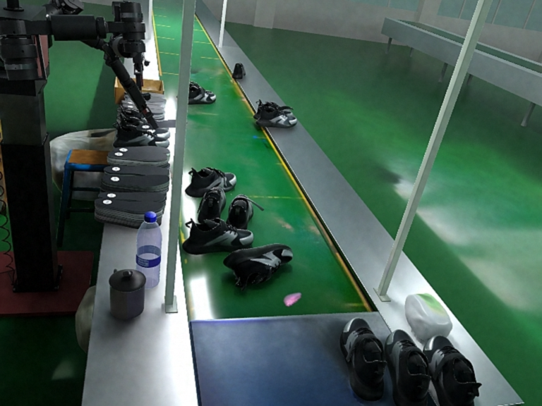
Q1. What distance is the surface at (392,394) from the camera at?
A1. Roughly 1118 mm from the viewpoint.

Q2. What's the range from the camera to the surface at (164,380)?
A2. I'd say 1047 mm.

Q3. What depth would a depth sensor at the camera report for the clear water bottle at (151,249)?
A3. Around 1230 mm.

